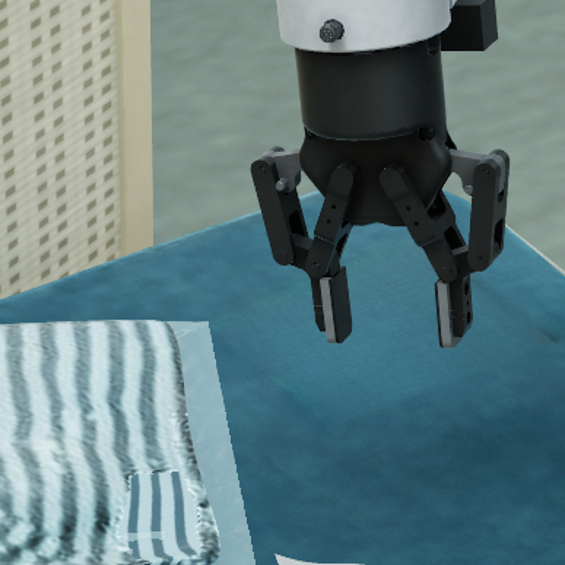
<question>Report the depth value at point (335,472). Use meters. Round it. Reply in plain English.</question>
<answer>Seen from the camera, point (335,472) lies at a depth of 1.7m.</answer>
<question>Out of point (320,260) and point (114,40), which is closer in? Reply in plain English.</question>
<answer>Comparing point (320,260) and point (114,40), the smaller distance from the camera belongs to point (320,260).</answer>
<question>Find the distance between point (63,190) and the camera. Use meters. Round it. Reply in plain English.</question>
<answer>In camera coordinates, point (63,190) has a depth of 2.2m.</answer>
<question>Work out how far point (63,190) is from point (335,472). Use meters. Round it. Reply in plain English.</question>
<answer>A straight line from point (63,190) to point (335,472) would be 0.6m long.</answer>
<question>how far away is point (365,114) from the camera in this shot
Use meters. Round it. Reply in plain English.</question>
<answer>The range from the camera to point (365,114) is 1.4m.</answer>
